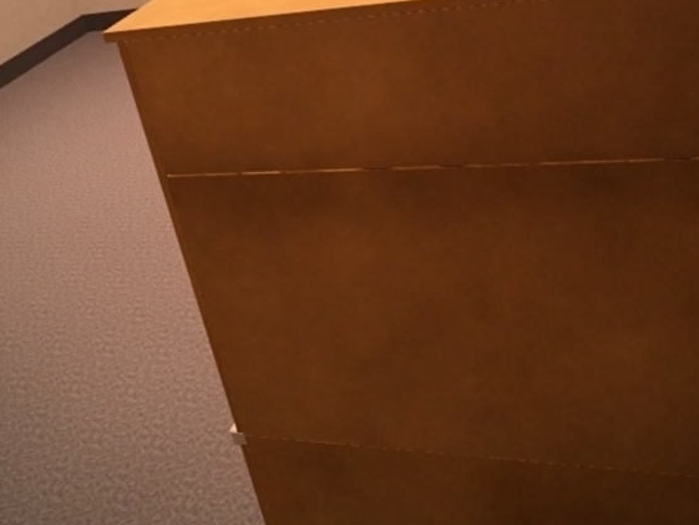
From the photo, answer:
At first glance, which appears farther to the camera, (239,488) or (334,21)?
(239,488)

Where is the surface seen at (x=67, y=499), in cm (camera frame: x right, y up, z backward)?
(-57.7, -48.6, -191.8)

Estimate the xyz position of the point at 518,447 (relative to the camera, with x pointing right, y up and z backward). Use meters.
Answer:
(0.154, -0.168, -0.871)

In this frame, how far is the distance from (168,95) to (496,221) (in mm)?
290

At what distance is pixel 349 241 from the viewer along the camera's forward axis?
807 mm

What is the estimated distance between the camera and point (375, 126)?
2.442 ft

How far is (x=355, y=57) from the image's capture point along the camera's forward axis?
2.357ft

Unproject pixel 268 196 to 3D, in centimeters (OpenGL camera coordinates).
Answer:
(-6.9, 5.7, -80.8)

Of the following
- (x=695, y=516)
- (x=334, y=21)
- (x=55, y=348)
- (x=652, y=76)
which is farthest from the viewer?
(x=55, y=348)

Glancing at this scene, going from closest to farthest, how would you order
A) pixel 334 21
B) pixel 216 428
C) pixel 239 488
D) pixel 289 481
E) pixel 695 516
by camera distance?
pixel 334 21
pixel 695 516
pixel 289 481
pixel 239 488
pixel 216 428

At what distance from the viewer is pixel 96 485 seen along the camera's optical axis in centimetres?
194.0

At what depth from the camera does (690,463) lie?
0.820 metres

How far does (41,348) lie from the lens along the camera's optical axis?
245.0cm

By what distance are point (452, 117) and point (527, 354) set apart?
0.726 ft

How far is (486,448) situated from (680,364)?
20.0cm

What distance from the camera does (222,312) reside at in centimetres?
89.7

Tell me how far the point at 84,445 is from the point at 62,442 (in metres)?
0.061

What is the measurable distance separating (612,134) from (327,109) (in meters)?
0.217

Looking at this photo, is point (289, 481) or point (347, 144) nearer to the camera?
point (347, 144)

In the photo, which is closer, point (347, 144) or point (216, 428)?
point (347, 144)

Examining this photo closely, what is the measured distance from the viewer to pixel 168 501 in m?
1.859

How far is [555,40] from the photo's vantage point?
26.21 inches

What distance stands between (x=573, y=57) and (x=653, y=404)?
0.307 meters
